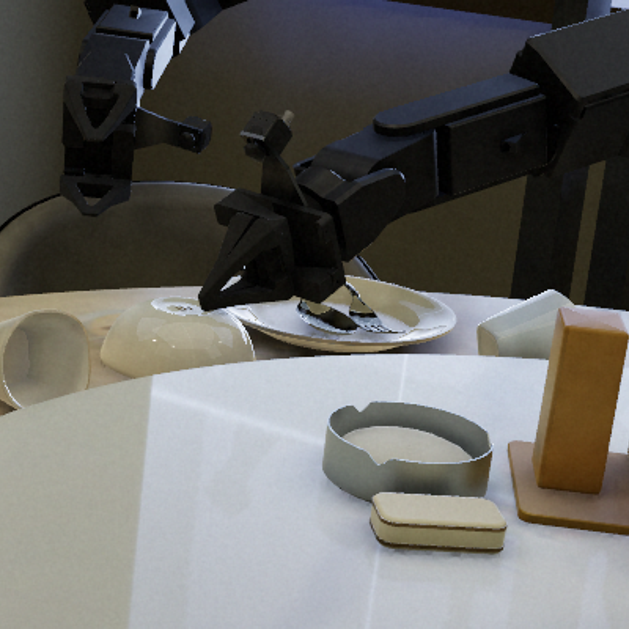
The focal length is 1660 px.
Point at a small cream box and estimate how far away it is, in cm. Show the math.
Location: (400, 510)
Endpoints: (369, 519), (507, 527)
Size in the image = sqrt((507 - 369)^2 + (527 - 519)^2) = 138 px
Physical size: about 7.5 cm
Distance = focal length * physical size / size in the image = 1660 * 7.5 / 138 = 90.2 cm
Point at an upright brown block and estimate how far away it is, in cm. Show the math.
Location: (582, 428)
Endpoints: (564, 490), (595, 310)
Size in the image = sqrt((595 - 564)^2 + (490 - 310)^2) = 183 px
Physical size: about 10.8 cm
Distance = focal length * physical size / size in the image = 1660 * 10.8 / 183 = 98.0 cm
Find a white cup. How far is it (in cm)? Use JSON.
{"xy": [24, 349], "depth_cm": 117.3}
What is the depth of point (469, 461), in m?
0.948
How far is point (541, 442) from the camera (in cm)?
98.5
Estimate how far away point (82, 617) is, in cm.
79.1
